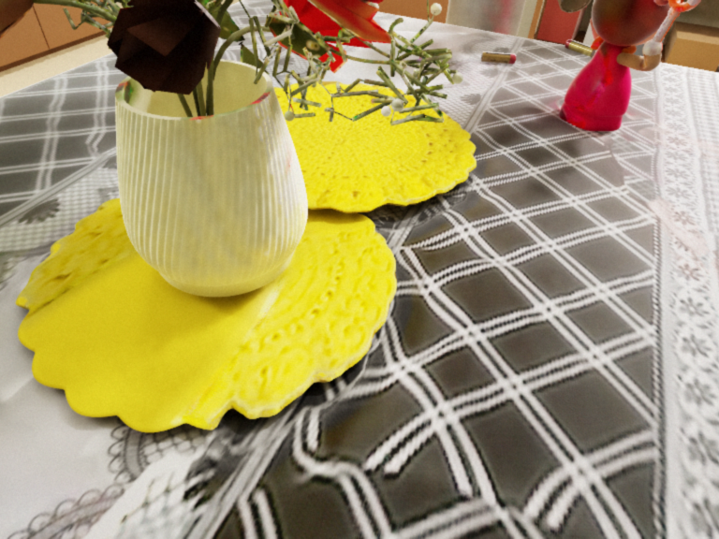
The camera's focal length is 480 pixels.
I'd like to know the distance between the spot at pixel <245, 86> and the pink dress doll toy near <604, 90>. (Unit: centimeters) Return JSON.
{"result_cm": 42.0}
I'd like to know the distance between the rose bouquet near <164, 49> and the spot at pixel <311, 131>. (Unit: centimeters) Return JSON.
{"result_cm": 37.2}
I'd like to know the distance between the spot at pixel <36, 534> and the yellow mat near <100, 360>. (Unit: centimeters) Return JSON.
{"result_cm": 9.8}
